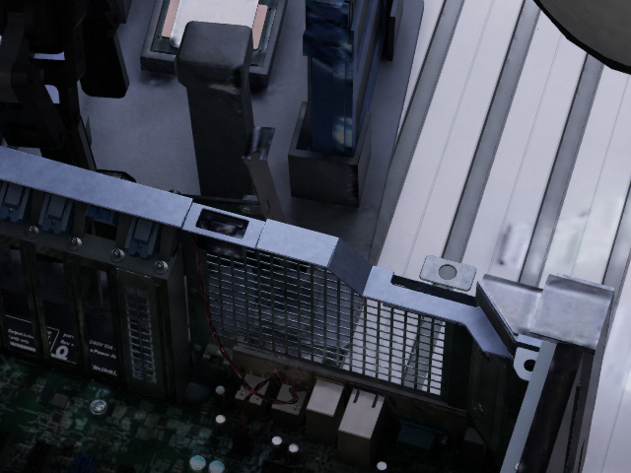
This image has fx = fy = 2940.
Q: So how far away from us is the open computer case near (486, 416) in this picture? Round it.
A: 1.3 meters
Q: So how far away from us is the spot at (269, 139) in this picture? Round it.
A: 1.3 meters
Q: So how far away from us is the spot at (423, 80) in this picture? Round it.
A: 1.5 meters
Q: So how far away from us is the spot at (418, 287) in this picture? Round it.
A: 1.3 meters
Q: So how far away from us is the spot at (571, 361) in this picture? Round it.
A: 1.2 meters
